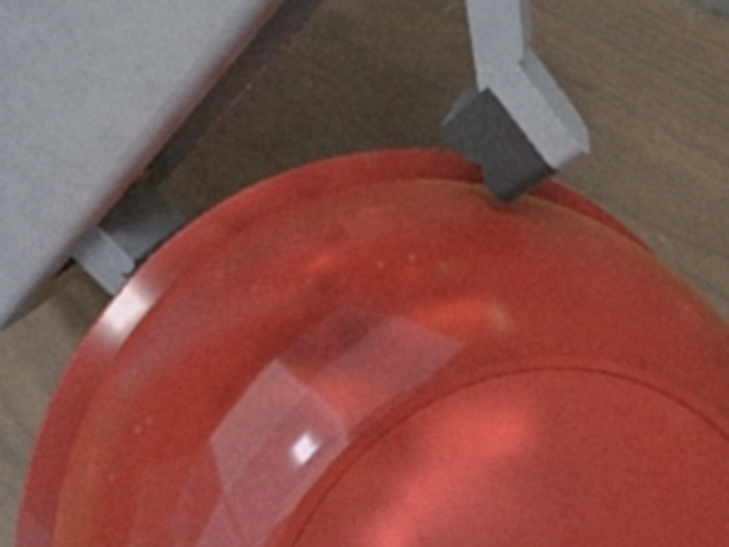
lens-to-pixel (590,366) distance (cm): 7.6
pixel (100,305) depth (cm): 19.0
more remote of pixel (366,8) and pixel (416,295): pixel (366,8)
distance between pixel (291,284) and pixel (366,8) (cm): 18.5
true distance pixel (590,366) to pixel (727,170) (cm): 15.5
